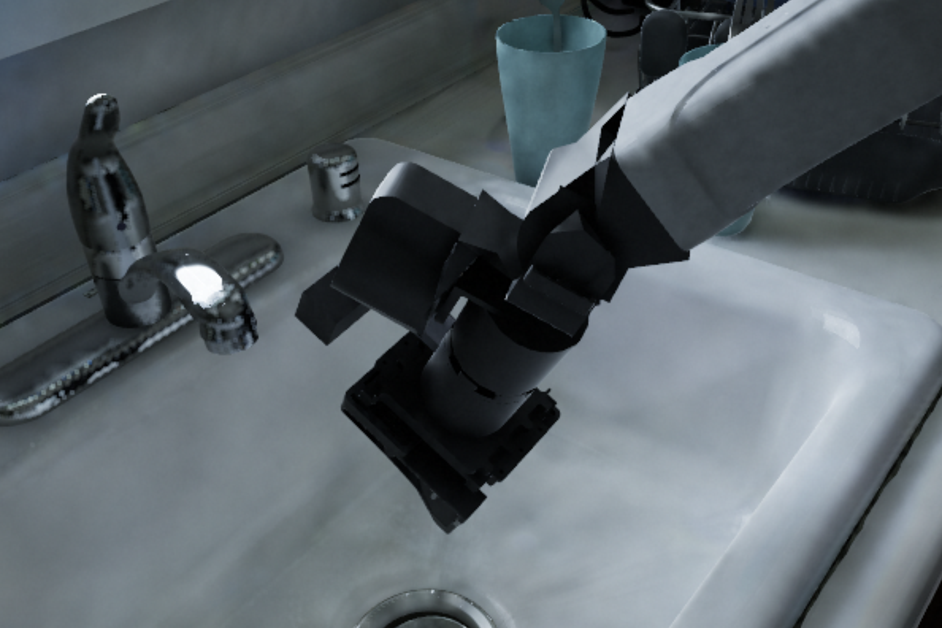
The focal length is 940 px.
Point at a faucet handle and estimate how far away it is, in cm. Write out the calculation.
Pixel: (95, 194)
Endpoints: (66, 183), (128, 166)
Size in pixels = sqrt((128 - 66)**2 + (183 - 166)**2) = 64 px
True size ~ 3.9 cm
Distance from the camera = focal length * true size / size in pixels = 940 * 3.9 / 64 = 57.3 cm
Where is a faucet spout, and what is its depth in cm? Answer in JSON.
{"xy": [208, 294], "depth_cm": 42.7}
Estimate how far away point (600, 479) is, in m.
0.81
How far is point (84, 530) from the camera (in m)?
0.62
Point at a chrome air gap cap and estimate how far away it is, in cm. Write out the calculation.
Pixel: (340, 187)
Endpoints: (332, 142), (339, 221)
Size in pixels = sqrt((339 - 332)**2 + (221 - 142)**2) = 79 px
True size ~ 6.3 cm
Distance from the camera = focal length * true size / size in pixels = 940 * 6.3 / 79 = 75.0 cm
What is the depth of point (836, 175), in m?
0.79
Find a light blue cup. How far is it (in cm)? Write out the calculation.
Pixel: (565, 107)
Endpoints: (504, 101), (594, 101)
Size in pixels = 594 - 504 = 90 px
True size ~ 7.4 cm
Distance from the camera = focal length * true size / size in pixels = 940 * 7.4 / 90 = 77.3 cm
